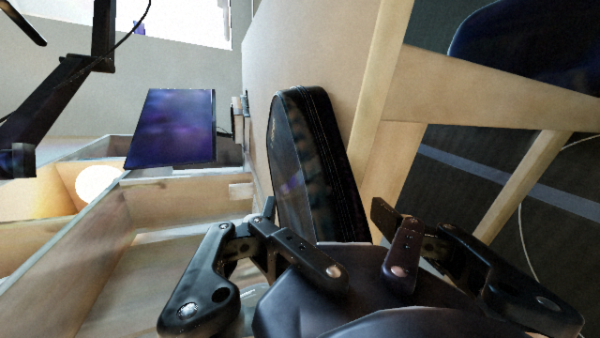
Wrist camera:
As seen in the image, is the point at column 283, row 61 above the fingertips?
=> yes
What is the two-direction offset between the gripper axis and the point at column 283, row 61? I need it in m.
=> 0.040 to the left, 0.177 up
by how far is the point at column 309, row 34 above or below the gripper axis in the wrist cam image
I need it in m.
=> 0.177 up
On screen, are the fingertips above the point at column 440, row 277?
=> yes
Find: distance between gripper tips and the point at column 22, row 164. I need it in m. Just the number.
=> 0.327
